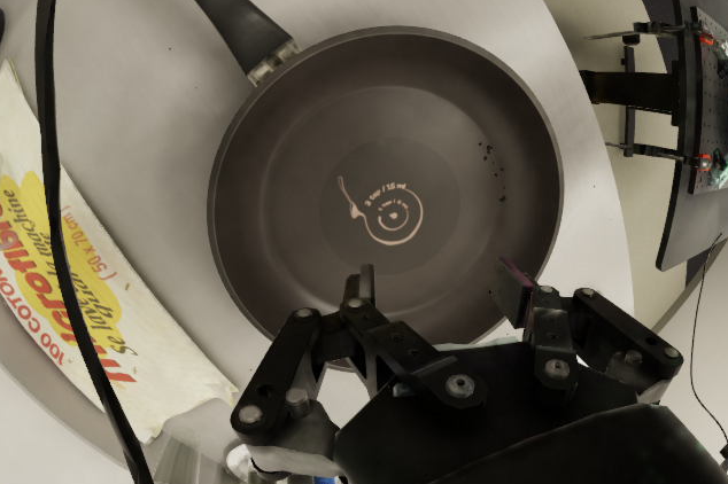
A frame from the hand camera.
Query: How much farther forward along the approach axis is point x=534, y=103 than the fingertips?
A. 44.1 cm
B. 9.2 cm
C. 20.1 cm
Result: B. 9.2 cm
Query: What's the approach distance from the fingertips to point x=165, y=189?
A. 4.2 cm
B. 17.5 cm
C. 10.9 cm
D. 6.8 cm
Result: C. 10.9 cm
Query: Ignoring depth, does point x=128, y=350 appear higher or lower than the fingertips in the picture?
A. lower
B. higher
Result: A. lower
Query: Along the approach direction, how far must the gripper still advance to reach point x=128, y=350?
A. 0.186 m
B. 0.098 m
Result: B. 0.098 m
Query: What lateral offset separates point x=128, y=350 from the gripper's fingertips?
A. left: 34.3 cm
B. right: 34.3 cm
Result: A. left: 34.3 cm
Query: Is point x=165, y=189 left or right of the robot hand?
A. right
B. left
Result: B. left
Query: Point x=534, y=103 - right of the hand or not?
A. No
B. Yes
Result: B. Yes
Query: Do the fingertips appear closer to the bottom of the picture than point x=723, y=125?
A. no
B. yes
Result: B. yes
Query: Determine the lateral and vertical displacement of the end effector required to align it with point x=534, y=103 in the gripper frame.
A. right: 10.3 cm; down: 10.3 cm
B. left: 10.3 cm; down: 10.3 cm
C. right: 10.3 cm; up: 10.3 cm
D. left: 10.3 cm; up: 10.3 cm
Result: C. right: 10.3 cm; up: 10.3 cm
